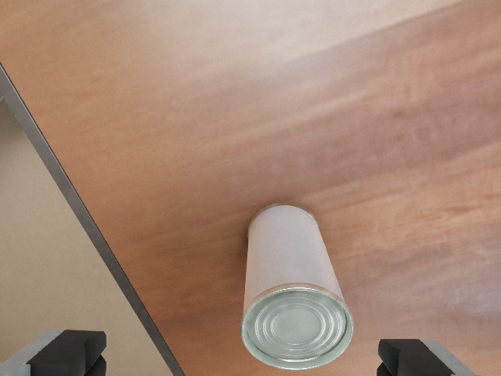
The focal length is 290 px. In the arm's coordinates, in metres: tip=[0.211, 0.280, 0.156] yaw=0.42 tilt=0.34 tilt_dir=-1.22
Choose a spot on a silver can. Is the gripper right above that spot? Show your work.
Silver can: at (278, 308)
Spot straight below the gripper: (253, 185)
Error right in the picture ≈ 0.014 m
Error up in the picture ≈ -0.027 m
Picture right, in the arm's axes = (cos(yaw), sin(yaw)) = (cos(0.42), sin(0.42)) = (0.913, 0.408)
Picture up, in the arm's axes = (-sin(yaw), cos(yaw)) = (-0.408, 0.913)
Move = error right × picture right + error up × picture up = 0.014 × (0.913, 0.408) + (-0.027) × (-0.408, 0.913) = (0.024, -0.019) m
New position = tip + move = (0.211, 0.280) + (0.024, -0.019) = (0.235, 0.261) m
Length of the move = √(0.024² + (-0.019)²) = 0.031 m
Lined up (within 0.02 m)? 0.031 ≥ 0.02, so no
